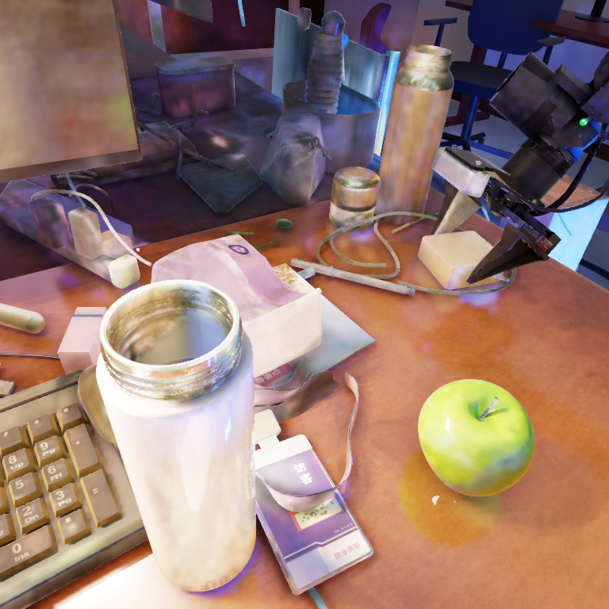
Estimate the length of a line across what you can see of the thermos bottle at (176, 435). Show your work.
True size ≈ 6.2 cm
Endpoints: (115, 437), (254, 434)
Size in pixels = √((254 - 115)² + (437 - 434)²) = 139 px
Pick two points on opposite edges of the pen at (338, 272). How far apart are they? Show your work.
True size ≈ 14.8 cm
Endpoints: (291, 260), (414, 293)
Size in pixels = √((414 - 291)² + (293 - 260)²) = 127 px
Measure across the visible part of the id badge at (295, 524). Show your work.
True size ≈ 5.9 cm
Endpoints: (268, 540), (343, 499)
Size in pixels = √((343 - 268)² + (540 - 499)²) = 85 px
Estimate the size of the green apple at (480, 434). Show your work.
True size ≈ 7.7 cm
Endpoints: (427, 461), (525, 412)
Size in pixels = √((525 - 427)² + (461 - 412)²) = 110 px
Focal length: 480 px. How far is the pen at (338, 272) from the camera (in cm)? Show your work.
Depth = focal length · true size / size in pixels = 480 · 14.8 / 127 = 55.9 cm
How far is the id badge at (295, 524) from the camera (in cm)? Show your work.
Depth = focal length · true size / size in pixels = 480 · 5.9 / 85 = 33.3 cm
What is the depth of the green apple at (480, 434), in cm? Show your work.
Depth = focal length · true size / size in pixels = 480 · 7.7 / 110 = 33.6 cm
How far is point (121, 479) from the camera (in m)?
0.320
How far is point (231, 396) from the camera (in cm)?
19.2
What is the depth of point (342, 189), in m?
0.612
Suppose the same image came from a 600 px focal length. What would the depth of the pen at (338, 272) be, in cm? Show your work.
Depth = focal length · true size / size in pixels = 600 · 14.8 / 127 = 69.9 cm
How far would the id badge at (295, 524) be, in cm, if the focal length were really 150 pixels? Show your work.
Depth = focal length · true size / size in pixels = 150 · 5.9 / 85 = 10.4 cm
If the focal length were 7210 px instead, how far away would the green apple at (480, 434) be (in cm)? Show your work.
Depth = focal length · true size / size in pixels = 7210 · 7.7 / 110 = 504.7 cm
